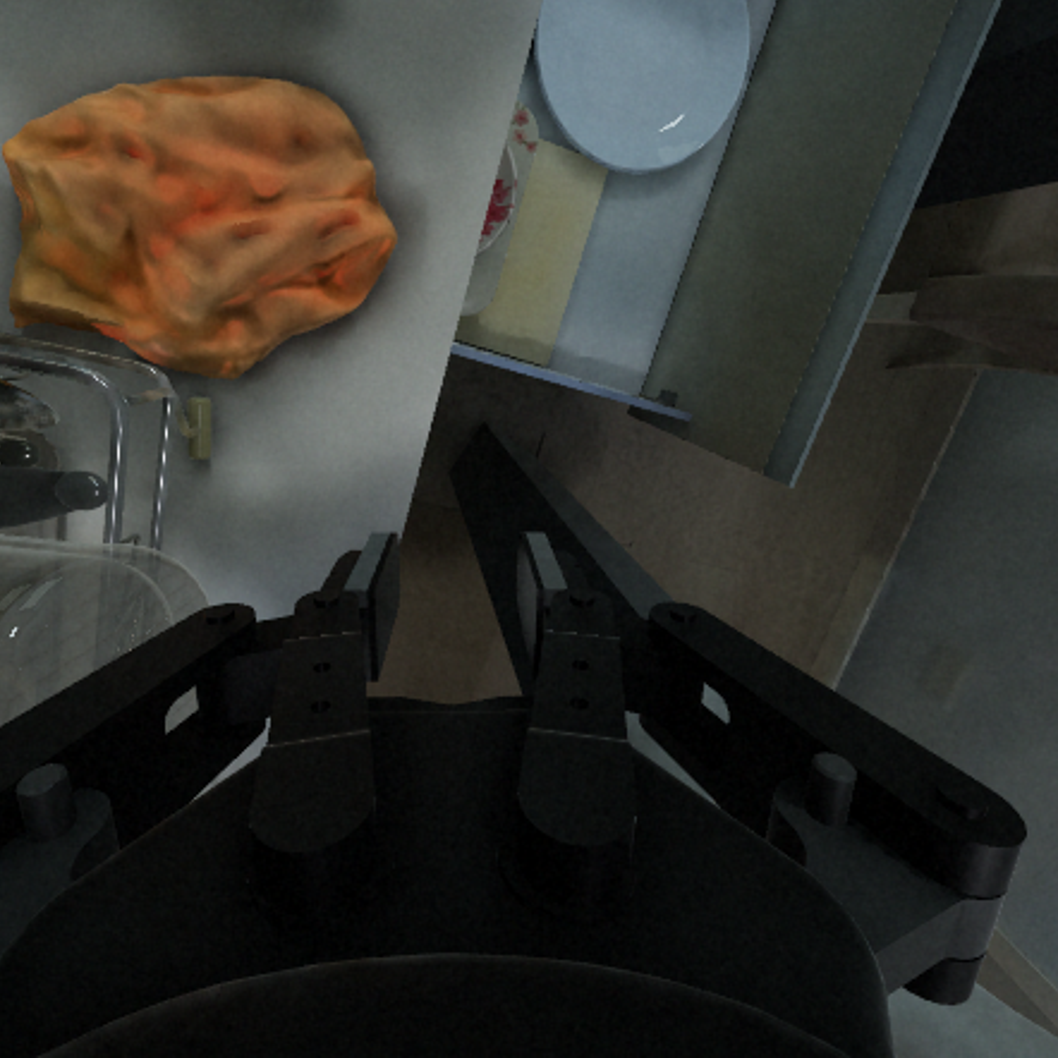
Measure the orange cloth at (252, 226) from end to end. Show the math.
Real span ≈ 19.7 cm
Opposite edges: (21, 237), (389, 220)
Apparent span = √((389 − 21)² + (237 − 220)²) = 368 px
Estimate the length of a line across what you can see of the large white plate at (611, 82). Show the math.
Real span ≈ 25.8 cm
Opposite edges: (536, 39), (748, 39)
Apparent span = 748 − 536 = 212 px
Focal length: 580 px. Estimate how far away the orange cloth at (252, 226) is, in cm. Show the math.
Depth = focal length × real span ÷ apparent span = 580 × 19.7 ÷ 368 = 31.0 cm
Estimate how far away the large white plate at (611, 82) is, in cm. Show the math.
Depth = focal length × real span ÷ apparent span = 580 × 25.8 ÷ 212 = 70.6 cm
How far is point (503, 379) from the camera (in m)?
1.277
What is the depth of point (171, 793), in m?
0.092
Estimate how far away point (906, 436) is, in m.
1.479
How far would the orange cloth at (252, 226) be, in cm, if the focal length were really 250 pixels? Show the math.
Depth = focal length × real span ÷ apparent span = 250 × 19.7 ÷ 368 = 13.4 cm
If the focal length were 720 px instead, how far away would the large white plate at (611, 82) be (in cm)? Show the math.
Depth = focal length × real span ÷ apparent span = 720 × 25.8 ÷ 212 = 87.6 cm
